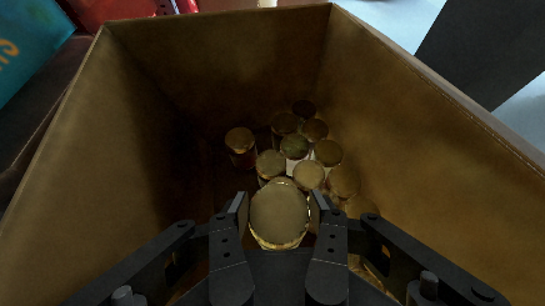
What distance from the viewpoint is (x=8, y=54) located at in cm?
18.9

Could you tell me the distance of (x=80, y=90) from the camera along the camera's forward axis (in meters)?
0.15

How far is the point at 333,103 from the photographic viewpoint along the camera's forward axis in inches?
11.80

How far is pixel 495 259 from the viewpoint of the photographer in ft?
0.44

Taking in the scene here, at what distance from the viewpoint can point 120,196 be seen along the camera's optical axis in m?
0.16

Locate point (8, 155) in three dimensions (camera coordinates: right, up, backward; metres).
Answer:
(-0.192, 0.000, -0.156)

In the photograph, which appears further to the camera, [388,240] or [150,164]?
[150,164]

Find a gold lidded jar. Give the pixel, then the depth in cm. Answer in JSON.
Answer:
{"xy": [241, 161], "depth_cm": 35.0}

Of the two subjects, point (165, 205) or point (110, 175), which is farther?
point (165, 205)

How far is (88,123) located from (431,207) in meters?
0.30

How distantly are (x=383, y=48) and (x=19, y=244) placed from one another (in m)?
0.28

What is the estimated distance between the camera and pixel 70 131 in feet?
0.44

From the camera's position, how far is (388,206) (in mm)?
241

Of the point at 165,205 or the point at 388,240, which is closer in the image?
the point at 388,240

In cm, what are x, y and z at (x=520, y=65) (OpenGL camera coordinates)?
(40.2, 14.2, -26.9)

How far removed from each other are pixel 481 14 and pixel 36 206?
1.718ft

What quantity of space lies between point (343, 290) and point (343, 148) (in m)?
0.28

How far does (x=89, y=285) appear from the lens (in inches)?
2.82
